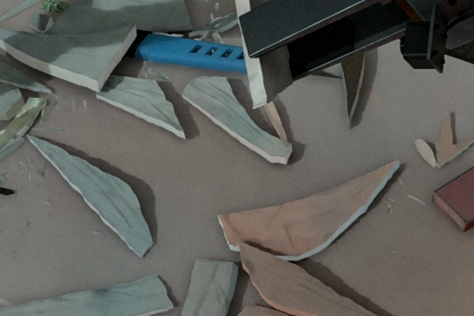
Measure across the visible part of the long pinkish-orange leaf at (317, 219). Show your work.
Real size ≈ 4.5 cm
Edge pixels: (310, 195), (326, 246)
Size in pixels = √((326 − 310)² + (246 − 195)²) = 53 px
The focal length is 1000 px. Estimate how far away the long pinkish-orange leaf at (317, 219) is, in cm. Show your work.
Depth = focal length × real size ÷ size in pixels = 1000 × 4.5 ÷ 53 = 84.9 cm
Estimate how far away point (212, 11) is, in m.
0.990
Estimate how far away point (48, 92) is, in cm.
91.1
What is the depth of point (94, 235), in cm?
81.2
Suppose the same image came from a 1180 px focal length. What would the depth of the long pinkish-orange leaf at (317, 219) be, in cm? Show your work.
Depth = focal length × real size ÷ size in pixels = 1180 × 4.5 ÷ 53 = 100.2 cm
